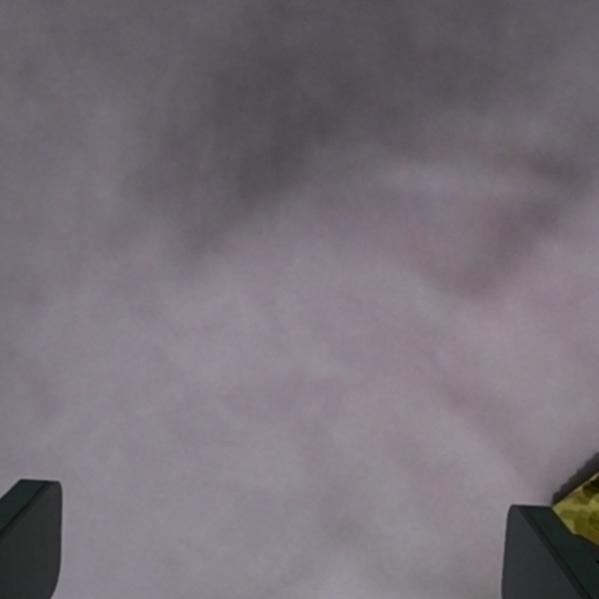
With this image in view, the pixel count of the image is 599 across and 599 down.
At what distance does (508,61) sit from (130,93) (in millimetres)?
127

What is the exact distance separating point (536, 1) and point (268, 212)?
0.373ft

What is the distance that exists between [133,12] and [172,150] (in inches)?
1.85

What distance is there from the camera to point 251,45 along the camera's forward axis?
0.246m

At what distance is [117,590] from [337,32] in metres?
0.209

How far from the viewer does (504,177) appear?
252 mm

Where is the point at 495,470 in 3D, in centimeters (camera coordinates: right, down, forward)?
(6.9, 6.0, 26.5)

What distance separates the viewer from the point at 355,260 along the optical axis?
255 millimetres

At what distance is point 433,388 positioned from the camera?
26.1 centimetres

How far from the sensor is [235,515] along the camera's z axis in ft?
0.874

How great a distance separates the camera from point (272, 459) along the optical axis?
0.264m

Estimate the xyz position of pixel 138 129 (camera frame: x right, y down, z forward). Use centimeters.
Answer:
(-5.4, -5.7, 25.0)

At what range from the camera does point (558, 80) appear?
24.8 centimetres

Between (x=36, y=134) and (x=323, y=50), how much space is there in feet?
0.330

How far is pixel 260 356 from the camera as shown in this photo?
0.851ft

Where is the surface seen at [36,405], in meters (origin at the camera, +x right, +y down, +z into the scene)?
(-0.092, 0.037, 0.261)

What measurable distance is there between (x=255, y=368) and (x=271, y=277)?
0.033 metres

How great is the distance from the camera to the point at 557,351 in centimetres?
26.0
